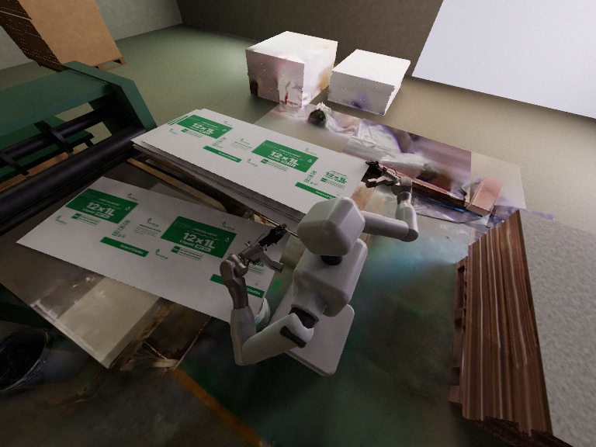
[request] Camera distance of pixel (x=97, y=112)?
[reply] The scene depth at pixel (x=97, y=112) is 1.58 m.
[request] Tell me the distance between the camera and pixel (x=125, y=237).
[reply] From where the picture was taken, pixel (x=125, y=237) is about 1.18 m away.
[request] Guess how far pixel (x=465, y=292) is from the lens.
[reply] The depth of pixel (x=465, y=292) is 1.77 m.
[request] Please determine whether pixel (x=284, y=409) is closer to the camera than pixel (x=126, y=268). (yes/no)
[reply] No
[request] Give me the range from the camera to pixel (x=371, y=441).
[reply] The distance from the camera to pixel (x=371, y=441) is 1.32 m.
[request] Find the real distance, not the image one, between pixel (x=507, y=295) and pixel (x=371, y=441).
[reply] The 3D distance between pixel (x=507, y=295) and pixel (x=371, y=441) comes to 1.28 m.
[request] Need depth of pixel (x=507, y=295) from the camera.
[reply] The camera is separated from pixel (x=507, y=295) by 1.37 m.
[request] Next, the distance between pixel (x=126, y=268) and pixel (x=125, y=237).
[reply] The 3D distance between pixel (x=126, y=268) and pixel (x=125, y=237) comes to 0.21 m.
